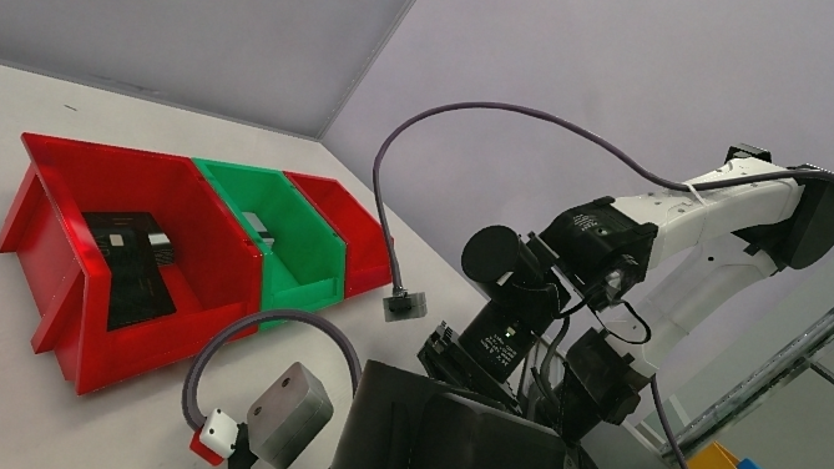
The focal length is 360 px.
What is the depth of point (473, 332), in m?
0.342
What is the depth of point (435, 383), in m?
0.118
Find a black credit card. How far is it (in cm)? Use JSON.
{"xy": [163, 243], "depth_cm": 33.6}
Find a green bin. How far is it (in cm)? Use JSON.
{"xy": [309, 248], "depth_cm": 42.7}
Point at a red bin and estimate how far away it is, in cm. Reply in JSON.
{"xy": [51, 242], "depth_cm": 23.9}
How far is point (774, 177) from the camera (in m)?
0.320
